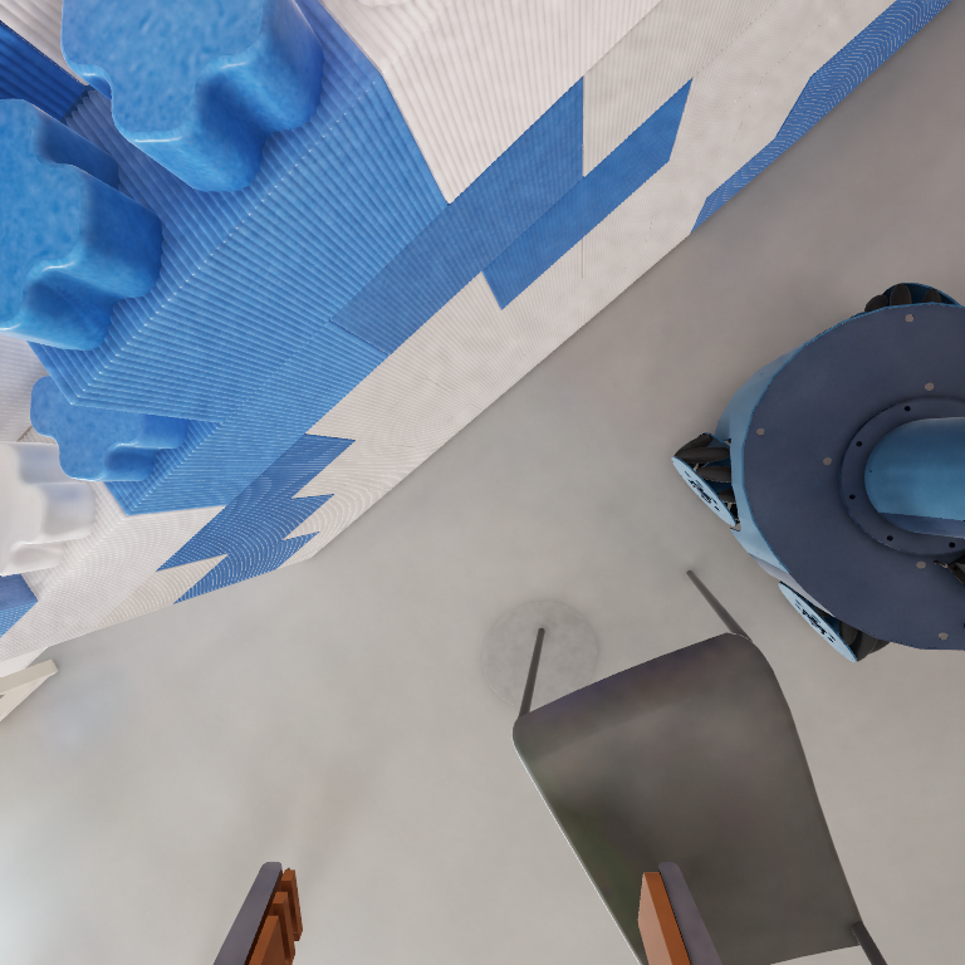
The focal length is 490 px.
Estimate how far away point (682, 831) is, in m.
0.719
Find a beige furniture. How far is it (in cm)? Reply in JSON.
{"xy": [32, 677], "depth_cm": 141.7}
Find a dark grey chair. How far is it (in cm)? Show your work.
Position in the image: (645, 759)
Endpoints: (573, 851), (806, 760)
Size in the image = √((806 − 573)² + (851 − 760)²) = 250 px
Real size ≈ 36.5 cm
Depth = focal length × real size ÷ size in the image = 490 × 36.5 ÷ 250 = 71.5 cm
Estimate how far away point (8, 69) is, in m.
0.301
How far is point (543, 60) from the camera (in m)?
0.369
